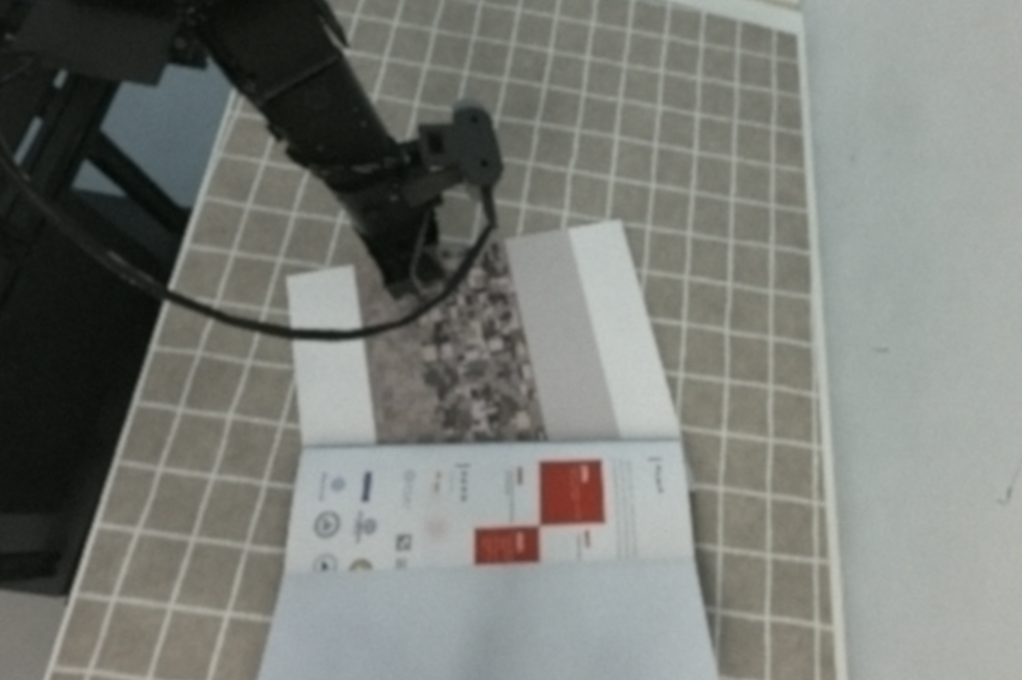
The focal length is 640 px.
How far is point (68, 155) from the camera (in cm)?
60.1
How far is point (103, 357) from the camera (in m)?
0.932
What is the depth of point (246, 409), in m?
0.499
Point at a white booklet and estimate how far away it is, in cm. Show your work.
Location: (383, 546)
Opposite edges: (269, 627), (699, 593)
Span in the image = sqrt((699 - 269)^2 + (627 - 593)^2) = 431 px
Actual span: about 29.1 cm
Distance = focal length * actual span / span in the image = 640 * 29.1 / 431 = 43.2 cm
